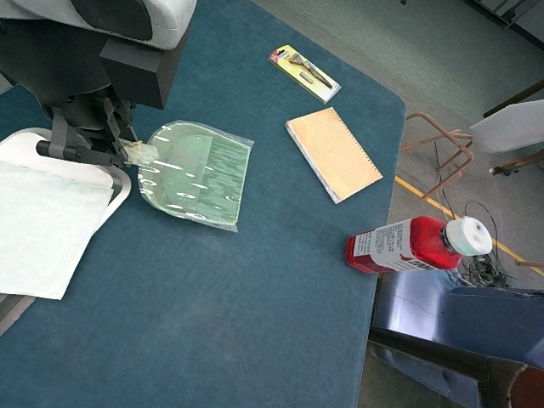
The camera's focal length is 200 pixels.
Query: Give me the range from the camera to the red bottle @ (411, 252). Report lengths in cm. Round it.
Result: 27 centimetres or so.
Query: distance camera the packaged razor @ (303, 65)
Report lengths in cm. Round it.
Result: The camera is 53 centimetres from the packaged razor @ (303, 65).
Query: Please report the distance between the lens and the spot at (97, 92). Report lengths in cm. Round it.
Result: The camera is 15 centimetres from the spot at (97, 92).
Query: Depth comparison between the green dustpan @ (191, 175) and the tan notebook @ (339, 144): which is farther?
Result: Probably the tan notebook.
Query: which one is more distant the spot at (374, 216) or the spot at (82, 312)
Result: It's the spot at (374, 216).
